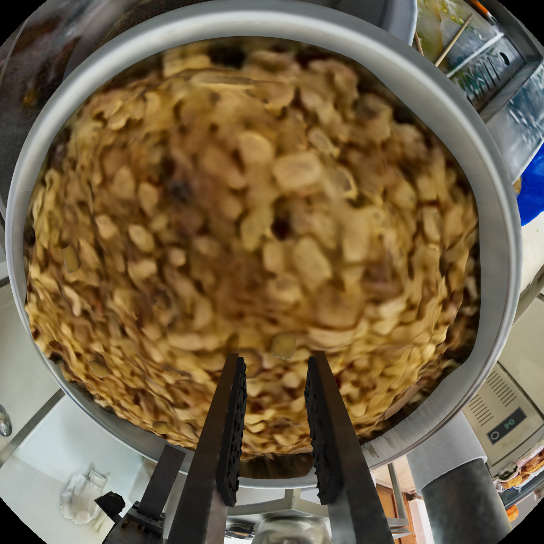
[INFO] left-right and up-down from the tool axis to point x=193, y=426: left: 6 cm and down: 7 cm
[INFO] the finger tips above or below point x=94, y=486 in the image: above
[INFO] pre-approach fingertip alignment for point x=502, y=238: right: 12 cm and up: 6 cm
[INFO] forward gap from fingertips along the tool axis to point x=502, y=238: 1 cm
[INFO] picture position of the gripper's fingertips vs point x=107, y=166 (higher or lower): lower
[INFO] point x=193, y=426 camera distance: 14 cm
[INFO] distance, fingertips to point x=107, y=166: 11 cm
